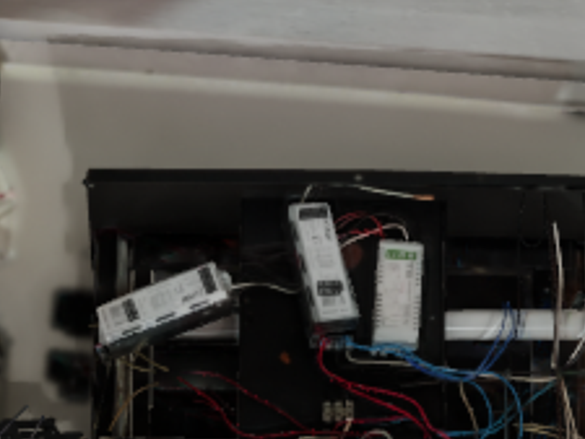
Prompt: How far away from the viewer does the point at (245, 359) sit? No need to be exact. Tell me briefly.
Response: Estimated at 15 feet.

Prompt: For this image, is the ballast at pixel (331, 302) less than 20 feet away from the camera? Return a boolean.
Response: true

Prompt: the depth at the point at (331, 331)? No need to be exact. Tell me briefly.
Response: Approximately 15 feet.

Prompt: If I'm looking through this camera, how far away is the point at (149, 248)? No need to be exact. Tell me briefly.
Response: About 15 feet.

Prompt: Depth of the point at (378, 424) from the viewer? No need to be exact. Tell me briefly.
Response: Looks like 15 feet.

